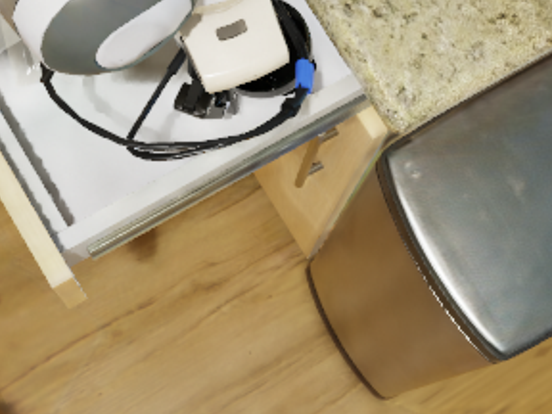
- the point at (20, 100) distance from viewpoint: 92.8 centimetres.
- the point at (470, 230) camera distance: 101.9 centimetres.
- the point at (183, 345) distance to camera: 161.0 centimetres.
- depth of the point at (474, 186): 103.0 centimetres.
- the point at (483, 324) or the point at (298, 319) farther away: The point at (298, 319).
